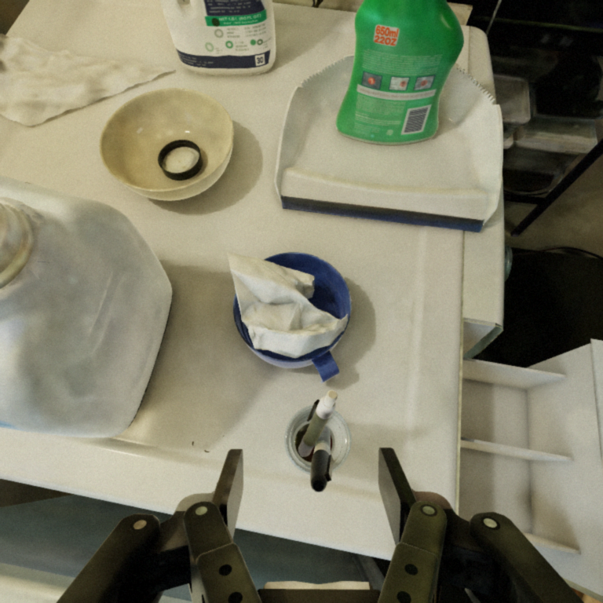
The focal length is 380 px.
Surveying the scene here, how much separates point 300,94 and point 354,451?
1.314 feet

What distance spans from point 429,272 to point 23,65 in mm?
583

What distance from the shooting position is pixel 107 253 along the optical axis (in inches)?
9.83

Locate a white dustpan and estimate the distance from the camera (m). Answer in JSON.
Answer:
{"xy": [458, 191], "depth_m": 0.436}

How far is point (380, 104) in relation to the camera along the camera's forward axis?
0.422 m

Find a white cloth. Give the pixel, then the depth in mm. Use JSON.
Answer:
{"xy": [74, 81], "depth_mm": 505}

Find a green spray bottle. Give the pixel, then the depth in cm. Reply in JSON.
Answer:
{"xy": [399, 95], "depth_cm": 40.9}

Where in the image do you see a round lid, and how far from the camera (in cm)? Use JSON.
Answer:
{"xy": [185, 166], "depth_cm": 45.1}

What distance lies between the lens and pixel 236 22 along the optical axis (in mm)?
455

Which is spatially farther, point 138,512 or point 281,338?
point 138,512

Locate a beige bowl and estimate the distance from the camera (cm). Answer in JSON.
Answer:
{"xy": [157, 113], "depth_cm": 45.5}

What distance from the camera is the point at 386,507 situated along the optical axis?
16.0 centimetres

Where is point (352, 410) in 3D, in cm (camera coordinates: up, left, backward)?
(-10.2, -4.8, -35.9)

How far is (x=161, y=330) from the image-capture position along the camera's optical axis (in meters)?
0.370

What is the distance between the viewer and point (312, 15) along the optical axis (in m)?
0.563

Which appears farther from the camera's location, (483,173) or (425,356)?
(483,173)

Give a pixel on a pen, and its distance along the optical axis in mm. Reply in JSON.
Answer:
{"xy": [320, 418], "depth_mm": 240}

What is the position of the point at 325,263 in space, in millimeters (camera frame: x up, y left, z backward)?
(36, -23, -361)

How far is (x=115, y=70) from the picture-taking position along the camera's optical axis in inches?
20.24

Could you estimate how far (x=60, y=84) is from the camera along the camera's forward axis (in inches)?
19.69

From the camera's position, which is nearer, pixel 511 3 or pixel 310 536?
pixel 310 536

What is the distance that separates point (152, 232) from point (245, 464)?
0.266 meters

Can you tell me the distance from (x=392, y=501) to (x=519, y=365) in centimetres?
148.5
